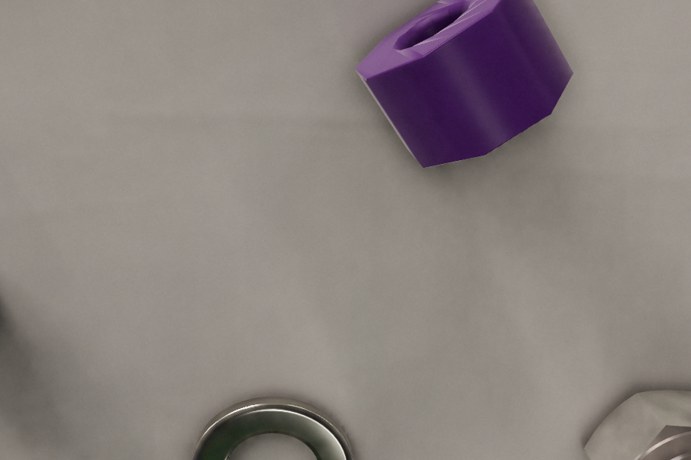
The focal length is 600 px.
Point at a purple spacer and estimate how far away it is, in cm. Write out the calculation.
Position in the image: (473, 97)
Edge pixels: (390, 122), (546, 25)
Size in pixels = sqrt((546 - 390)**2 + (122 - 25)**2) = 184 px
Actual size ~ 2.7 cm
Distance = focal length * actual size / size in pixels = 600 * 2.7 / 184 = 8.8 cm
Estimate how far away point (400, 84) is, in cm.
9.0
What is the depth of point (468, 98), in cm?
8.6
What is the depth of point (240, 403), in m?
0.13
